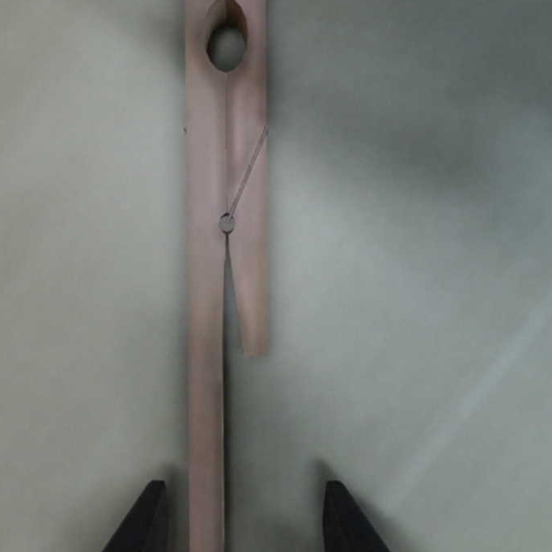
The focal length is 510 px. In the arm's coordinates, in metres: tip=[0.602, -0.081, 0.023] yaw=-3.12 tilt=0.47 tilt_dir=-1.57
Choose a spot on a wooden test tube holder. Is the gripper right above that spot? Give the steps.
Wooden test tube holder: pixel (224, 129)
Where the gripper would land: (244, 474)
Gap right in the picture ~ -0.005 m
Gap up in the picture ~ 0.080 m
Picture right, in the arm's axes = (cos(yaw), sin(yaw)) = (cos(-3.12), sin(-3.12)) = (-1.000, -0.022)
Picture up, in the arm's axes = (-sin(yaw), cos(yaw)) = (0.022, -1.000)
Move = gap right * picture right + gap up * picture up = -0.005 * (-1.000, -0.022) + 0.080 * (0.022, -1.000) = (0.007, -0.080) m
New position = tip + move = (0.602, -0.081) + (0.007, -0.080) = (0.609, -0.161) m
Length of the move = sqrt(0.007**2 + (-0.080)**2) = 0.080 m
Lined up (within 0.02 m)? 0.080 >= 0.02, so no
